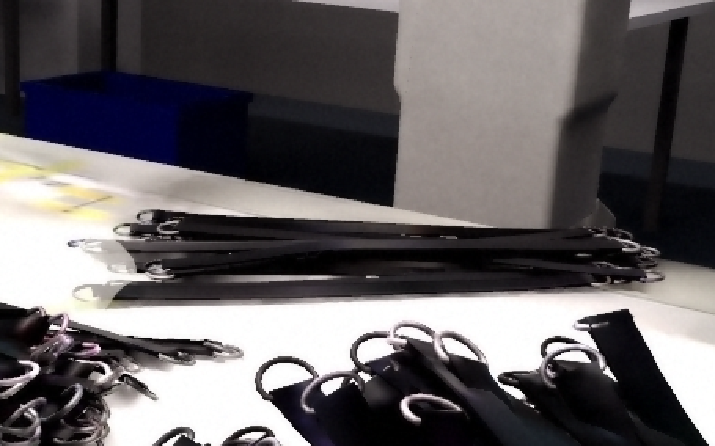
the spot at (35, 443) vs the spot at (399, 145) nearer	The spot at (35, 443).
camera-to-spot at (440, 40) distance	46.9 inches.
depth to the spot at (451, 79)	47.0 inches.
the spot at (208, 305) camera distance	31.0 inches.
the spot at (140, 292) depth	30.7 inches.
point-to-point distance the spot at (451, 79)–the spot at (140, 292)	19.9 inches.
